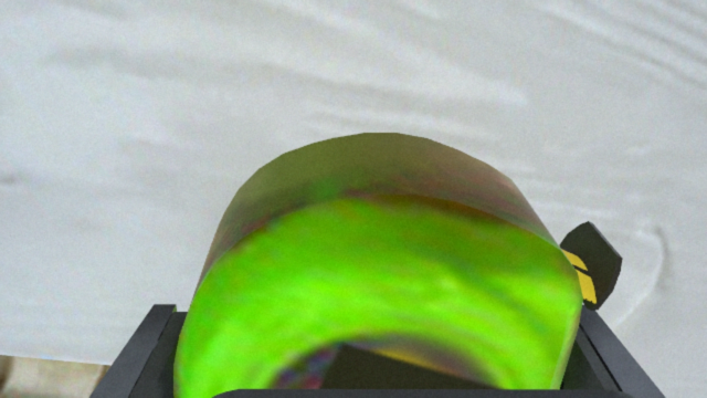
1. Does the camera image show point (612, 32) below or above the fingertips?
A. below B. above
B
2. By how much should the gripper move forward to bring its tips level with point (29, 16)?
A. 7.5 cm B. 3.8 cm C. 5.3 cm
B
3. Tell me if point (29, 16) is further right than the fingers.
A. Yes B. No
B
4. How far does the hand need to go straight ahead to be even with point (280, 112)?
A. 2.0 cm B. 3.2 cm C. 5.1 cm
C
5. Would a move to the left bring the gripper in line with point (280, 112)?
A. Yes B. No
A
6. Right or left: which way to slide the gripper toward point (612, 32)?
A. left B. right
B
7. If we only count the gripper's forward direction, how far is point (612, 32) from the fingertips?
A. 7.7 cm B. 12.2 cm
A
